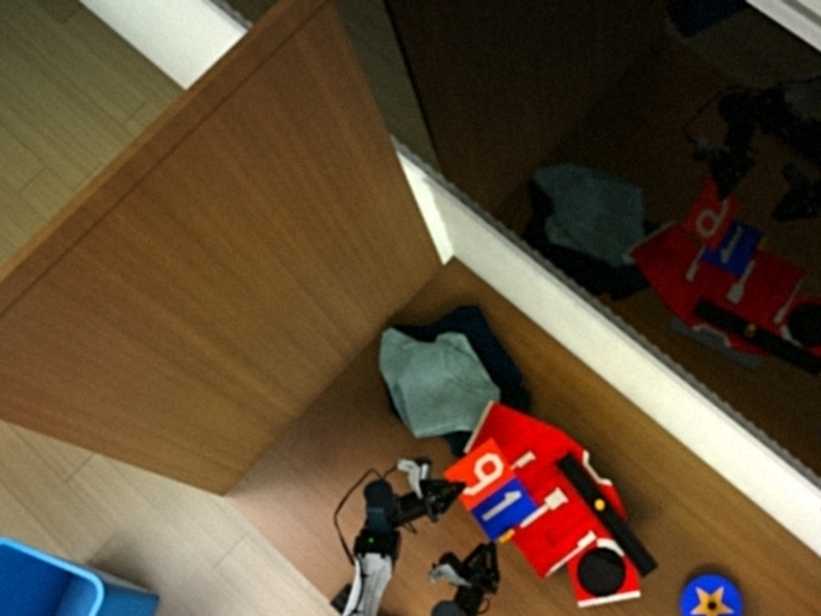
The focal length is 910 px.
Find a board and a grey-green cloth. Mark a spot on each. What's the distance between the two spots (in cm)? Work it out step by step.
Board: pixel (563, 544), depth ≈ 196.9 cm
Grey-green cloth: pixel (424, 390), depth ≈ 211.9 cm
Gap across the image ≈ 46.0 cm
Depth gap = 211.9 − 196.9 = 15.0 cm
Straight-line distance = √(gap across the image² + depth gap²) = √(46.0² + 15.0²) = 48.4 cm
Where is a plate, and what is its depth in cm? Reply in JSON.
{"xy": [488, 460], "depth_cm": 190.8}
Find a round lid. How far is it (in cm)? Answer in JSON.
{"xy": [702, 599], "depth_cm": 200.4}
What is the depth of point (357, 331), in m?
2.143
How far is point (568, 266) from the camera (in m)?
1.697
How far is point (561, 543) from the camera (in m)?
1.970
